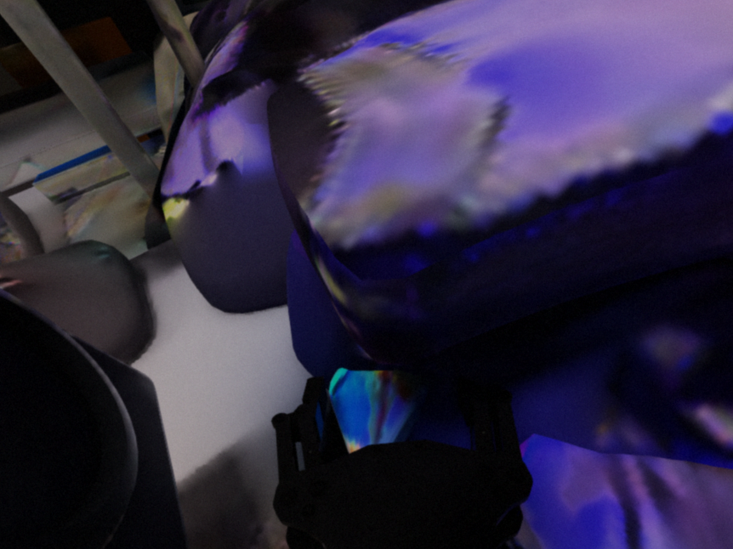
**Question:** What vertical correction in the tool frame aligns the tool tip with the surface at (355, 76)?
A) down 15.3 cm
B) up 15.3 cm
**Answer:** B

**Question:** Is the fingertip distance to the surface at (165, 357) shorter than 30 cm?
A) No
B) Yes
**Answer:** B

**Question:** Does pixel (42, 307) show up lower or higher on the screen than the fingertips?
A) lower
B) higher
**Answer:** B

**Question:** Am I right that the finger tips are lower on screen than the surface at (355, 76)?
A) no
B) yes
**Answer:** B

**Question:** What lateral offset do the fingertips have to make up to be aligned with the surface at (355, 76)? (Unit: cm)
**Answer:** left 1.3 cm

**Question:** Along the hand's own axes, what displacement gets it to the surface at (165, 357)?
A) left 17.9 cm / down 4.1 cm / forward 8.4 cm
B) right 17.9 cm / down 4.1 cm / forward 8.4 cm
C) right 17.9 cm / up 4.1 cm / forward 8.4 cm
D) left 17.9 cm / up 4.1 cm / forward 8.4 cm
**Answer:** A

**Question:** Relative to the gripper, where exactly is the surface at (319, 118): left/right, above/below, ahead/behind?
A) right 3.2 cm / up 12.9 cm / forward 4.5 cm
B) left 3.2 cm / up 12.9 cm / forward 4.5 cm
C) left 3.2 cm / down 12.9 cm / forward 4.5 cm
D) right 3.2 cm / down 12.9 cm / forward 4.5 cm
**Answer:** B

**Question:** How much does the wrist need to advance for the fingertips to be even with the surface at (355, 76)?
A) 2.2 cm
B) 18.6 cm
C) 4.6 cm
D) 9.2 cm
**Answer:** D

